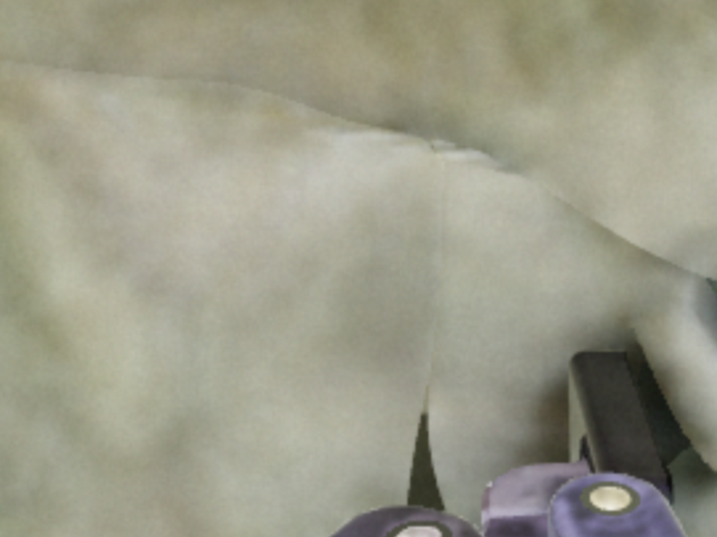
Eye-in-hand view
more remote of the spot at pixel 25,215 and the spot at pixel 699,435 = spot at pixel 25,215
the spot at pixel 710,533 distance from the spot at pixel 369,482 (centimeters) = 4.2
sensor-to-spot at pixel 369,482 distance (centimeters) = 16.5
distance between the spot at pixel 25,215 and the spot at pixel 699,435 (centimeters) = 8.9
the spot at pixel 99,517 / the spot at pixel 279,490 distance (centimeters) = 2.8
